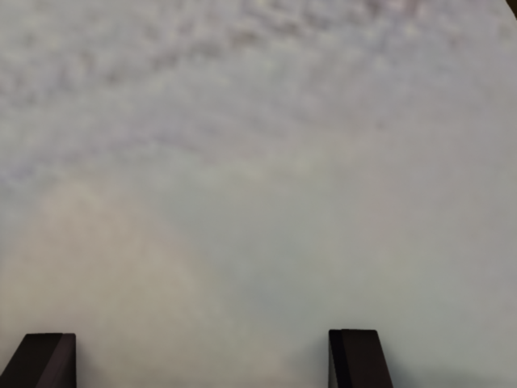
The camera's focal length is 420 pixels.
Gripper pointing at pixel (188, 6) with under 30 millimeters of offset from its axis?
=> no
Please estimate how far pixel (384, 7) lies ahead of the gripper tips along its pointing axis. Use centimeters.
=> 0.7 centimeters
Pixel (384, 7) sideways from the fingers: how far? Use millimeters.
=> right by 26 millimeters
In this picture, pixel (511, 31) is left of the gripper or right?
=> right
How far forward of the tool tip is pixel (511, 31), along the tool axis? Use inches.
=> 0.2 inches
